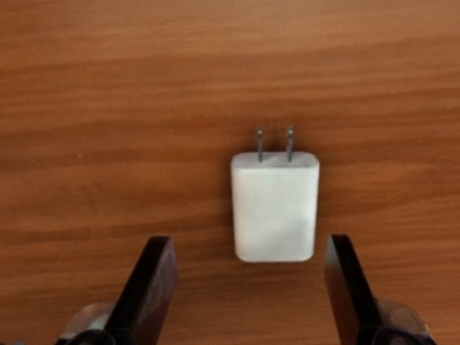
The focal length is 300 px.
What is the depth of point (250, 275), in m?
0.174
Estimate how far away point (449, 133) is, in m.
0.143
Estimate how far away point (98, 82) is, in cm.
13.3
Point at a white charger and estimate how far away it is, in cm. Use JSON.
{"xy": [286, 194], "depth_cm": 12.8}
